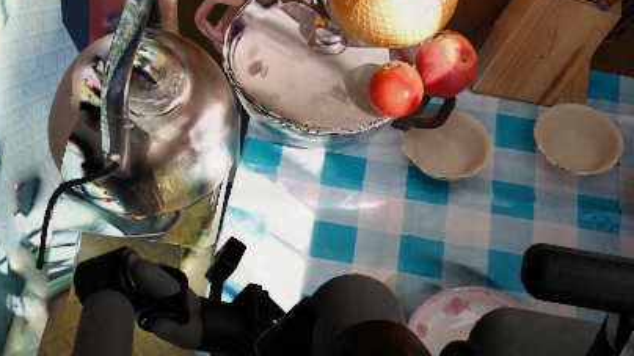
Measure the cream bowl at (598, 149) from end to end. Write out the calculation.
True span ≈ 11.4 cm
Opposite edges: (535, 139), (623, 139)
Span in the image = 623 - 535 = 88 px
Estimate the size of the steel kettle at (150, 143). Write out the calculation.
True span ≈ 23.6 cm
Opposite edges: (100, 39), (182, 208)
Span in the image = √((182 - 100)² + (208 - 39)²) = 188 px
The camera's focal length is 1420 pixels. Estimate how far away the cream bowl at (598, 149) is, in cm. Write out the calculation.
Distance from the camera = focal length × true span / span in the image = 1420 × 11.4 / 88 = 184.0 cm
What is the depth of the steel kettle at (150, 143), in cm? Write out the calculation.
Distance from the camera = focal length × true span / span in the image = 1420 × 23.6 / 188 = 178.3 cm
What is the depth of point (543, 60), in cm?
184.0
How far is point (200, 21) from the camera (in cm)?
185.5
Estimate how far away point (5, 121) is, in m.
1.922
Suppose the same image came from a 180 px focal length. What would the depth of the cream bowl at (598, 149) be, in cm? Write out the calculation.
Distance from the camera = focal length × true span / span in the image = 180 × 11.4 / 88 = 23.3 cm
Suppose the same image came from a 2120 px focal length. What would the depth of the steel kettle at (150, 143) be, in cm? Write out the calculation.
Distance from the camera = focal length × true span / span in the image = 2120 × 23.6 / 188 = 266.1 cm
